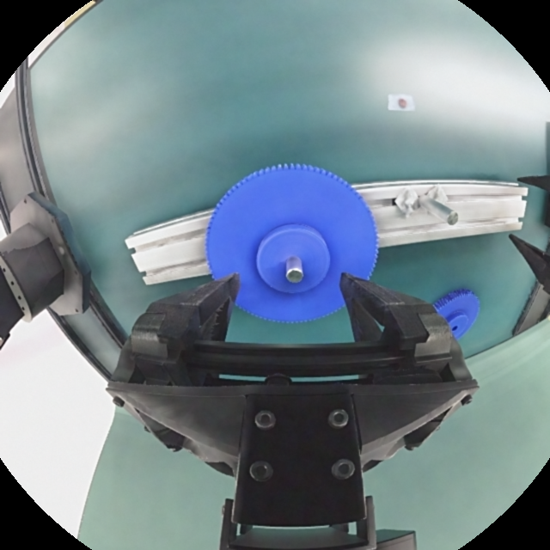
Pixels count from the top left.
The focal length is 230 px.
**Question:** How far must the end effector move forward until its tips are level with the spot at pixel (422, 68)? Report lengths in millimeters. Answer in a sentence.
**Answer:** The fingertips would draw even with the spot at pixel (422, 68) after a forward move of 85 millimetres.

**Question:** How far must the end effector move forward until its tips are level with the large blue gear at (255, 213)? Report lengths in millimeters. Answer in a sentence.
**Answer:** The fingertips would draw even with the large blue gear at (255, 213) after a forward move of 30 millimetres.

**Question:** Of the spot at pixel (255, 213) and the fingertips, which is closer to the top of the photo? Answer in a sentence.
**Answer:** The spot at pixel (255, 213) is nearer the top of the photo than the fingertips.

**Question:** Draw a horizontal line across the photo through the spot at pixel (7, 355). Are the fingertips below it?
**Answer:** No.

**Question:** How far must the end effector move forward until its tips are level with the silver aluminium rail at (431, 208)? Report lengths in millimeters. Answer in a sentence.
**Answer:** The fingertips would draw even with the silver aluminium rail at (431, 208) after a forward move of 28 millimetres.

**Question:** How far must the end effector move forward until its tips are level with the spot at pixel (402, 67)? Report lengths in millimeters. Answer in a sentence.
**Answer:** The fingertips would draw even with the spot at pixel (402, 67) after a forward move of 84 millimetres.

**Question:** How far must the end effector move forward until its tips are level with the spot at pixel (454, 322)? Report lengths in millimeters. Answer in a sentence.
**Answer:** The fingertips would draw even with the spot at pixel (454, 322) after a forward move of 61 millimetres.

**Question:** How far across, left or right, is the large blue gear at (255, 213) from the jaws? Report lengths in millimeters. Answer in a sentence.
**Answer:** The side offset from the fingertips to the large blue gear at (255, 213) works out to 28 millimetres left.

